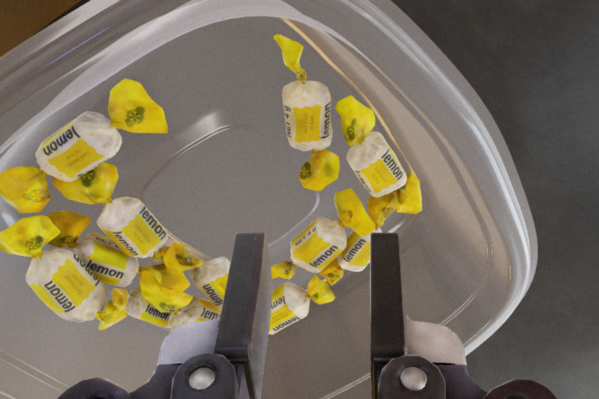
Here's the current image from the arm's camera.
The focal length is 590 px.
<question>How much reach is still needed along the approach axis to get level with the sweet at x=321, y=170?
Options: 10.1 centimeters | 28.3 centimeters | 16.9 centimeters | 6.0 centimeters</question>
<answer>6.0 centimeters</answer>
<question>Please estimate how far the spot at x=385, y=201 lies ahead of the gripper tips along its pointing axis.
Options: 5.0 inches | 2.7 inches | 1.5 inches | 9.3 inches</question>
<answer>2.7 inches</answer>
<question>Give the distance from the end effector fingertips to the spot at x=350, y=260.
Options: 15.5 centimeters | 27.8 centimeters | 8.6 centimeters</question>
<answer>8.6 centimeters</answer>
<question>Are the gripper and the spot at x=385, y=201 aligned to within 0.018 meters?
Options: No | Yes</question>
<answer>No</answer>
